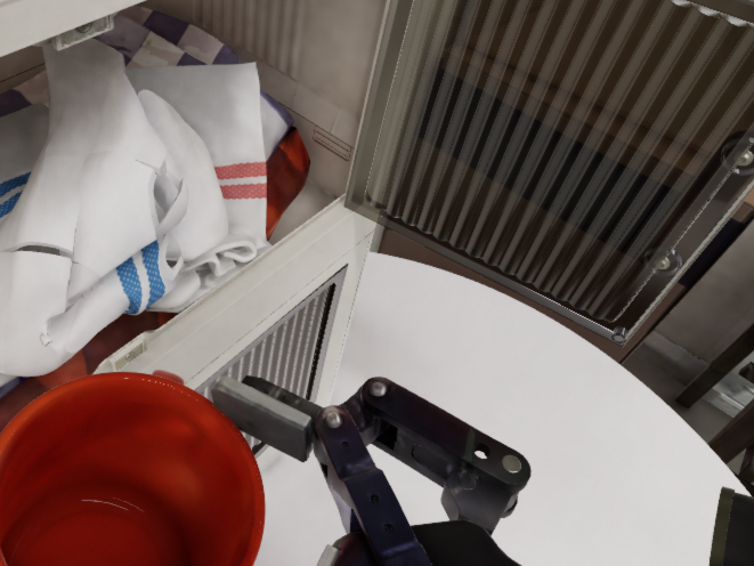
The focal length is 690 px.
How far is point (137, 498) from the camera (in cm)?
29.2
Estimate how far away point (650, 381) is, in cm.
169.8
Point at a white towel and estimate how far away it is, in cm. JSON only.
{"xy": [120, 159], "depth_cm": 33.5}
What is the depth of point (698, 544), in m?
0.656
